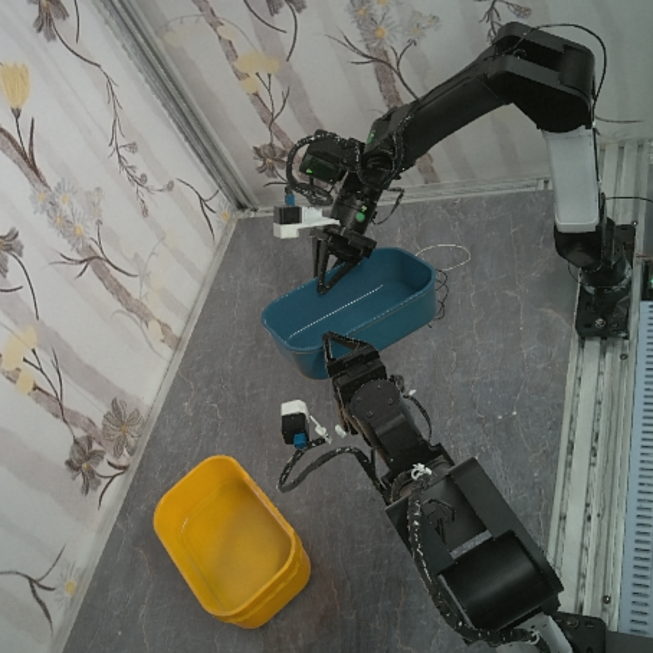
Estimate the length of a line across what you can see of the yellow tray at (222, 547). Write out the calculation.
Physical size: about 16.4 cm
Opposite edges: (181, 573), (269, 500)
Size in pixels = sqrt((269 - 181)^2 + (573 - 500)^2) = 114 px
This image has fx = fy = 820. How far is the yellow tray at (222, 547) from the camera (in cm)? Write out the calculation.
Depth = focal length * physical size / size in pixels = 820 * 16.4 / 114 = 118.0 cm
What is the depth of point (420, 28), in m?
1.36
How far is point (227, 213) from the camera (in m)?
1.83
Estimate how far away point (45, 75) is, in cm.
138.9
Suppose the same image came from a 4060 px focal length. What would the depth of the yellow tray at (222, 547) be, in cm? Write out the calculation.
Depth = focal length * physical size / size in pixels = 4060 * 16.4 / 114 = 584.1 cm
